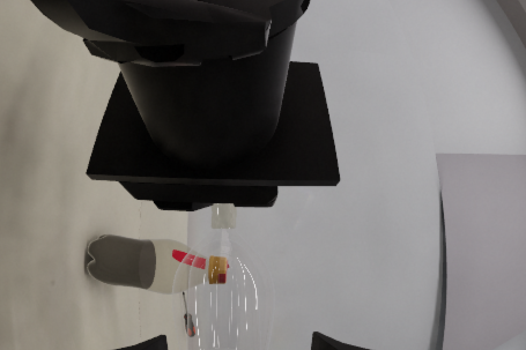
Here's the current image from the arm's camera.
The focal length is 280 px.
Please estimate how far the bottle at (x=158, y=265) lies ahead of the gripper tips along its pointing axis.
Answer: 10.6 centimeters.
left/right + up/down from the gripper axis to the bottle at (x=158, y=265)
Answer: Left by 8.1 centimeters, up by 1.1 centimeters.
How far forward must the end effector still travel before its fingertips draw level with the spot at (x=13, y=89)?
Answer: 0.5 centimeters.
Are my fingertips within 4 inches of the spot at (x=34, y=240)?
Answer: No.
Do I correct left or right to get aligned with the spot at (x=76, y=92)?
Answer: Left.
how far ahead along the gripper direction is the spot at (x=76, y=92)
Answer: 9.5 centimeters.
